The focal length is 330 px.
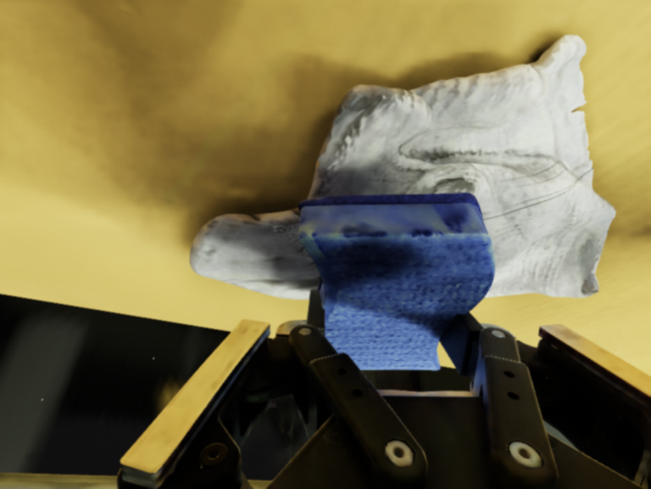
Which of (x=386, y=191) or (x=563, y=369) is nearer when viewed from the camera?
(x=563, y=369)

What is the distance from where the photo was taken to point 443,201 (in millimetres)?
117

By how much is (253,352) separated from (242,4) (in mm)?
114

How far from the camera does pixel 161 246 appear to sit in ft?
0.76

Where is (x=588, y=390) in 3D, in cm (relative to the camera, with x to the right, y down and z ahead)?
(8.6, 4.7, 10.7)

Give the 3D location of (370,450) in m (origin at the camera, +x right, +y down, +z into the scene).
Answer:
(0.009, 0.043, 0.068)

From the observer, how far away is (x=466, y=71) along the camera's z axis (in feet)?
0.40

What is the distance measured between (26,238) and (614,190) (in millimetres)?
367

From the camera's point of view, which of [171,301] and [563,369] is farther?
[171,301]

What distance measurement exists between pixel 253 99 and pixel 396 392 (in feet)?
0.40

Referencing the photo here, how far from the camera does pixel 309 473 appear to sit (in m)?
0.07

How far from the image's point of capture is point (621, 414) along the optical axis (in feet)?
0.30

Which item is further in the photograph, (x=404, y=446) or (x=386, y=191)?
(x=386, y=191)

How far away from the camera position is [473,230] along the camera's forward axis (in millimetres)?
107

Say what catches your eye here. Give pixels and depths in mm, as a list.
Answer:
- blue sponge (403,245): 112 mm

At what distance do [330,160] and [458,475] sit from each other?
0.10 metres

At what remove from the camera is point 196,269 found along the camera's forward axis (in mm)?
209

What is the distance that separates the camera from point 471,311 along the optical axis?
1.003ft
